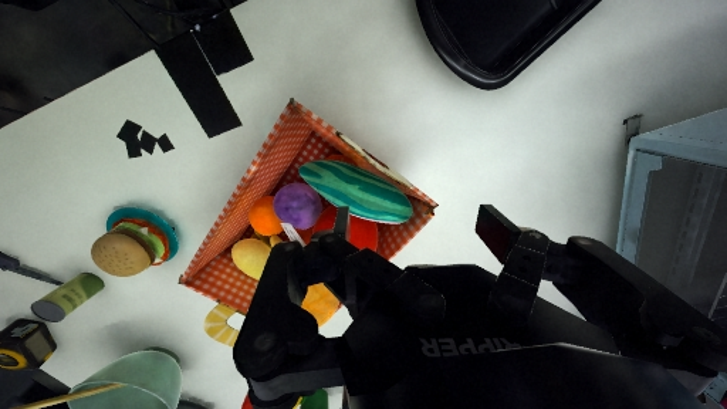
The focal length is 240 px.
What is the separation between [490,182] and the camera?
353 millimetres

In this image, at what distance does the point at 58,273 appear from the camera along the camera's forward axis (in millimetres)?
401

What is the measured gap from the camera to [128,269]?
12.54 inches

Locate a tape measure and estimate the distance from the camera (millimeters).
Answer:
[19, 342], 411 millimeters

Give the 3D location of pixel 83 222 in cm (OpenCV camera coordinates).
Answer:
(-42.3, 2.7, 36.3)

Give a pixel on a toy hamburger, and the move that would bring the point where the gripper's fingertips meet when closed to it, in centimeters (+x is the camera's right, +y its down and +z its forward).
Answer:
(108, 250), offset (-35.6, 5.4, 13.1)

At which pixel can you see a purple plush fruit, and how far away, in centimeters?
(288, 203), 27.6 centimeters

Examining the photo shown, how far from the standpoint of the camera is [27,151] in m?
0.318

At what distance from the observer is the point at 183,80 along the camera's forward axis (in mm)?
288

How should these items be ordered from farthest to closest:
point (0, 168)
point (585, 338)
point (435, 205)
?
point (0, 168) → point (435, 205) → point (585, 338)

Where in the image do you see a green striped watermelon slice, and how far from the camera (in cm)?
[362,185], 23.8 cm

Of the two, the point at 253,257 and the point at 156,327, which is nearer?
the point at 253,257

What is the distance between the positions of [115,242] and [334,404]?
1.874 feet

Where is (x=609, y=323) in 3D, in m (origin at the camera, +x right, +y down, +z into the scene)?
(0.093, 0.045, 0.091)

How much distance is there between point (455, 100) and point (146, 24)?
1196 millimetres

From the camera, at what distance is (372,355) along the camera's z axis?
66mm

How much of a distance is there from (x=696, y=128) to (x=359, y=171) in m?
0.378

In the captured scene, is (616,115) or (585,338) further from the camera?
(616,115)

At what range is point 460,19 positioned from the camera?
0.268 meters

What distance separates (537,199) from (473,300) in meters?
0.364

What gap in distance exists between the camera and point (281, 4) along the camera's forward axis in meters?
0.260

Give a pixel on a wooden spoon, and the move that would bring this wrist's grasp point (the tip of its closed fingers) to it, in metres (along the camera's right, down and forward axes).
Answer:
(115, 385), offset (-0.468, 0.313, 0.248)
